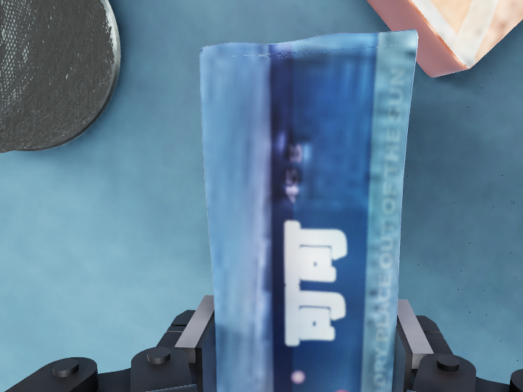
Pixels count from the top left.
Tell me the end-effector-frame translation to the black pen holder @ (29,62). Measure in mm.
82 mm to the left, 80 mm up and 12 mm forward
